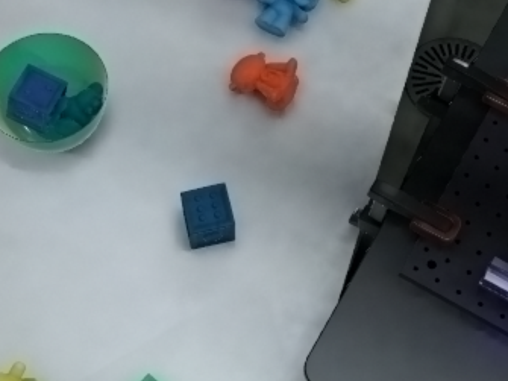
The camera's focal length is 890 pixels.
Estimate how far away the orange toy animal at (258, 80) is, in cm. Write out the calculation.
True span ≈ 8.6 cm
Opposite edges: (230, 75), (296, 87)
Apparent span = √((296 − 230)² + (87 − 75)²) = 67 px
Distance from the camera = focal length × true span / apparent span = 890 × 8.6 / 67 = 114.2 cm
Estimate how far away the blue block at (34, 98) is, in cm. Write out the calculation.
True span ≈ 7.3 cm
Opposite edges: (22, 124), (47, 73)
Apparent span = √((47 − 22)² + (124 − 73)²) = 57 px
Distance from the camera = focal length × true span / apparent span = 890 × 7.3 / 57 = 114.0 cm
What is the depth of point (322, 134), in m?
1.136
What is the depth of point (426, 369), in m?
0.918
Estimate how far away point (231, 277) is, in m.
1.062
